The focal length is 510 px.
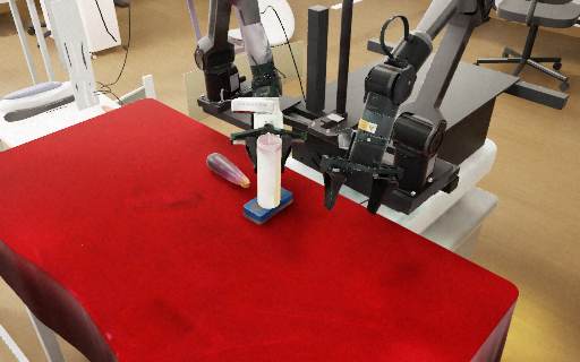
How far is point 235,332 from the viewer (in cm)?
87.4

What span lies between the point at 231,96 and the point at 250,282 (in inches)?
25.20

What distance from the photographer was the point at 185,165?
129.4 centimetres

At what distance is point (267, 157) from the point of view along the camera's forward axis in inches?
40.49

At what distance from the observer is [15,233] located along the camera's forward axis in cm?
108.1

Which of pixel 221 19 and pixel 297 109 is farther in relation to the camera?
pixel 297 109

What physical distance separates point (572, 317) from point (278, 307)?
1420mm

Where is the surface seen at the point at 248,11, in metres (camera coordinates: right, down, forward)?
(-0.090, -0.369, 1.121)

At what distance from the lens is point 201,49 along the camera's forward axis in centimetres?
132.2

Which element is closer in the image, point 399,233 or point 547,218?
point 399,233

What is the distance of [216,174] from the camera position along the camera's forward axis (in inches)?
49.66

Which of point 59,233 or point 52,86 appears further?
point 52,86

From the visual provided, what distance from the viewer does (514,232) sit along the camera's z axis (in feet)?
7.32

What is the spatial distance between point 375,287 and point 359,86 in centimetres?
82.5

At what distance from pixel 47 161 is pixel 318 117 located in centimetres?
71.8

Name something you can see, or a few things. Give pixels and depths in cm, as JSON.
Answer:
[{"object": "purple eggplant", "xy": [215, 164], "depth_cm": 123.9}, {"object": "white cylinder", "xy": [271, 163], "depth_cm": 103.7}]

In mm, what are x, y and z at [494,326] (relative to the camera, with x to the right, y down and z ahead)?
(352, 251, 884)

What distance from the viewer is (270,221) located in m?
1.12
